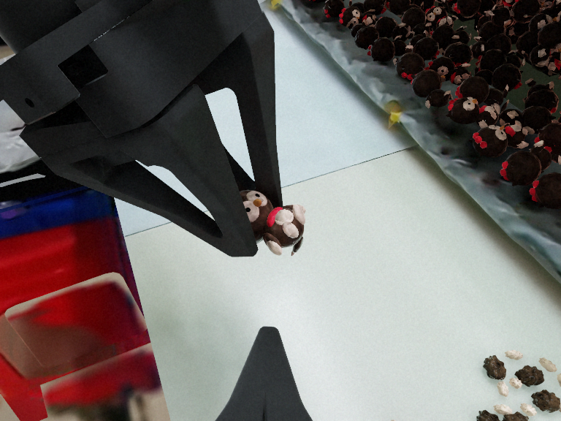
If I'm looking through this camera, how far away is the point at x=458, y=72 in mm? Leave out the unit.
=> 368
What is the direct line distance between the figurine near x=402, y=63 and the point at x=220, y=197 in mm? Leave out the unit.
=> 284
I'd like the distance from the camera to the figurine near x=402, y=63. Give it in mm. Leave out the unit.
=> 372
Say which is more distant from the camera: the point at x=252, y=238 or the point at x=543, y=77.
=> point at x=543, y=77
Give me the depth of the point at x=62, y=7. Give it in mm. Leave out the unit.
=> 114
